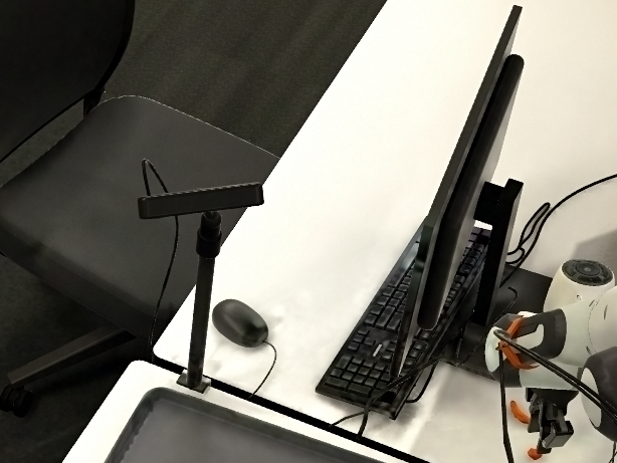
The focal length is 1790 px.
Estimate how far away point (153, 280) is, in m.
3.30
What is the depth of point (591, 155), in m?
3.20
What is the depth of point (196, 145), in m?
3.56
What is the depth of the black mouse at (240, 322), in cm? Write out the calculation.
Physical size: about 6.4 cm
Edge pixels: (229, 340), (251, 307)
Size in pixels = sqrt((251 - 229)^2 + (340 - 307)^2) = 40 px
Distance = focal length * physical size / size in pixels = 1790 * 6.4 / 40 = 286.4 cm
